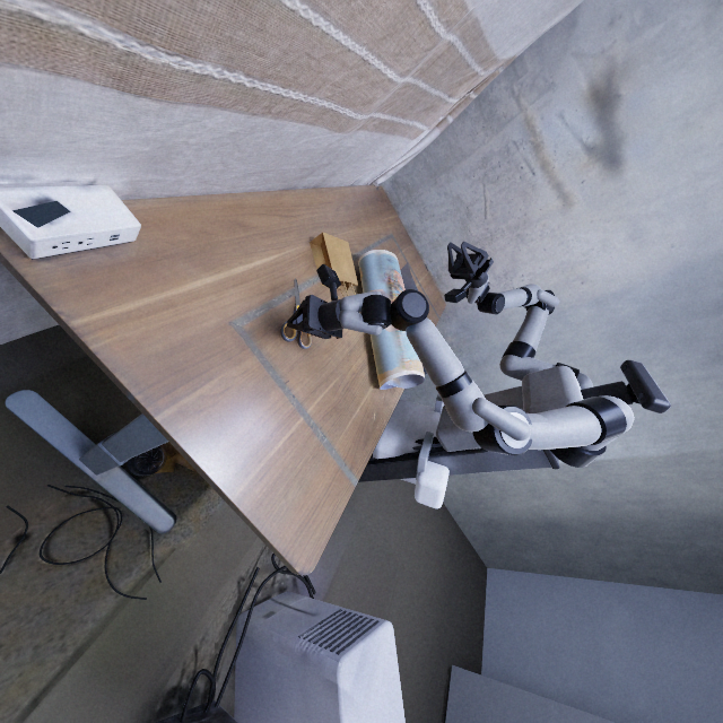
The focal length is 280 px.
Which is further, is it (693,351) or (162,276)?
(693,351)

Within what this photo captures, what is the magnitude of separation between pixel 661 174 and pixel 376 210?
3.598 feet

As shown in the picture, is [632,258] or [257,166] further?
[632,258]

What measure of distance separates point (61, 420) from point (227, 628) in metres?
0.99

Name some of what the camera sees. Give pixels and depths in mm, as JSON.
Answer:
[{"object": "white box", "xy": [89, 211], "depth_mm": 407}]

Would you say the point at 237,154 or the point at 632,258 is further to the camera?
the point at 632,258

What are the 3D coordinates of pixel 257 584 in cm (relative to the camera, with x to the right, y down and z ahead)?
(-45.7, 97.6, 123.1)

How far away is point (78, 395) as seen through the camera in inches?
39.41

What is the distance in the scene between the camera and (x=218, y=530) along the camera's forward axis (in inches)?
46.78

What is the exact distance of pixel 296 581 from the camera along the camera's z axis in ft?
4.47

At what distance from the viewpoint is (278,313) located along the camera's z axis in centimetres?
67.2

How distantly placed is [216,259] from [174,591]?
120.0 cm

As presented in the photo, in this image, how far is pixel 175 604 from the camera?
1017 millimetres

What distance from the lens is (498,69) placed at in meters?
1.05

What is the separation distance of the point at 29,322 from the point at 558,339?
1.99m

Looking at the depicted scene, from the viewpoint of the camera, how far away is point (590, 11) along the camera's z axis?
37.68 inches

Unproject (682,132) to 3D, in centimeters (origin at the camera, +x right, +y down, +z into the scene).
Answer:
(114.3, -81.4, 100.1)

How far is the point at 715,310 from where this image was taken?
1.19 meters
